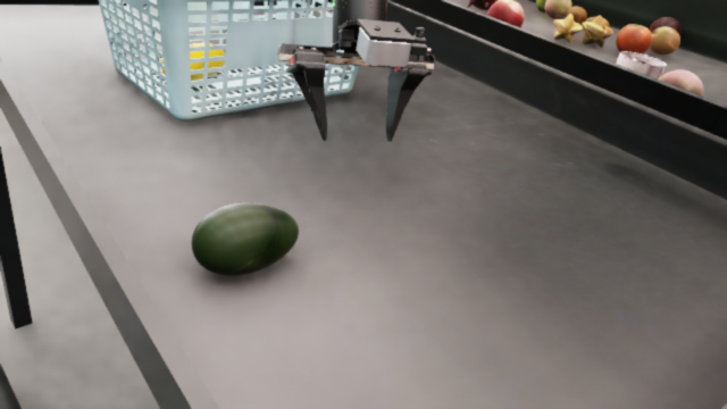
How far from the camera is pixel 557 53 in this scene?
3.459ft

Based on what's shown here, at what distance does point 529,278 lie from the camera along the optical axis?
601 millimetres

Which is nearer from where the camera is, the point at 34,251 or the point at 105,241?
the point at 105,241

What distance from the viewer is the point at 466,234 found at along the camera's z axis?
25.85 inches

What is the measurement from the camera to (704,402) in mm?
484

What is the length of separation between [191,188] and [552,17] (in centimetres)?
127.3

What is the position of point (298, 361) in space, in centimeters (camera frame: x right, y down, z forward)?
(-5.1, 12.4, 45.3)

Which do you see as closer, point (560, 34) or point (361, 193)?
point (361, 193)

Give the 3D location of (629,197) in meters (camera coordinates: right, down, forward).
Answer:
(0.375, -0.010, 0.811)

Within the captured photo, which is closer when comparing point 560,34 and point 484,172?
point 484,172

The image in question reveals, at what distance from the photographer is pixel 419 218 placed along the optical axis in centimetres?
67.1

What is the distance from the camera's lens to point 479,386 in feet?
1.511

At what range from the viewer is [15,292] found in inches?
55.74

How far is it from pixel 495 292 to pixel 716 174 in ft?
1.663

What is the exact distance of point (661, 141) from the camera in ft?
2.994

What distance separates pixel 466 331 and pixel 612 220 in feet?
1.097

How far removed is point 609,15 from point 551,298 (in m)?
1.331
